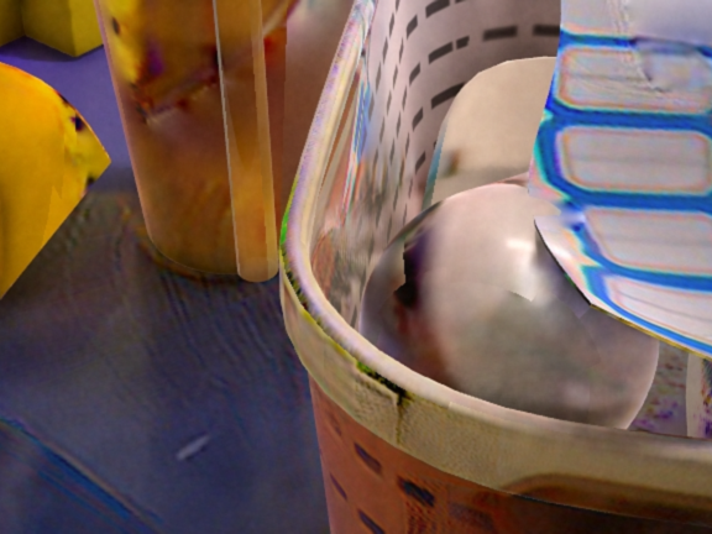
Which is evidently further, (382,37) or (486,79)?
(486,79)

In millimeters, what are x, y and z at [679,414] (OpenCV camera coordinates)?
(62, 28, 257)

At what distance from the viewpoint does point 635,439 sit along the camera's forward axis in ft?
0.64

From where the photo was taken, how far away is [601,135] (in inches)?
9.21

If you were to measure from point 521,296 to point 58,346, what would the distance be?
187 mm

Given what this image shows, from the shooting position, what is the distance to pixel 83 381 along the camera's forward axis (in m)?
0.35

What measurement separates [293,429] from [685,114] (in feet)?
0.47

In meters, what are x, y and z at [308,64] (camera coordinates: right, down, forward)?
(-0.012, -0.053, 0.348)

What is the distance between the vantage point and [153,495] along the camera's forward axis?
1.043ft

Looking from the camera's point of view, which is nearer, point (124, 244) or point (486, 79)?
point (486, 79)

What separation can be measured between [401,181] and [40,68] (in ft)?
0.61

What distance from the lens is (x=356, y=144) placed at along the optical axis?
0.933 ft

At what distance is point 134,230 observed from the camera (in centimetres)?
40.6

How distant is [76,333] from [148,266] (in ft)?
0.12

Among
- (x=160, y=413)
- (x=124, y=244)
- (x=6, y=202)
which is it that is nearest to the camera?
(x=160, y=413)

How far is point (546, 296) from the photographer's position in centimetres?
20.9

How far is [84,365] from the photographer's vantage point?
1.166 feet

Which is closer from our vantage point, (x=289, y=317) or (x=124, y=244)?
(x=289, y=317)

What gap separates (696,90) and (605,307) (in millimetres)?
67

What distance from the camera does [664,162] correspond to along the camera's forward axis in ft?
0.75

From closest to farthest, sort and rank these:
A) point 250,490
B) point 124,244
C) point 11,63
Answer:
1. point 250,490
2. point 124,244
3. point 11,63

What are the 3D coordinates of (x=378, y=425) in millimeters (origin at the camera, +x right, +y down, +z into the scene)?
(4, 25, 212)

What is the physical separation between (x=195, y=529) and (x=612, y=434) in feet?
0.46
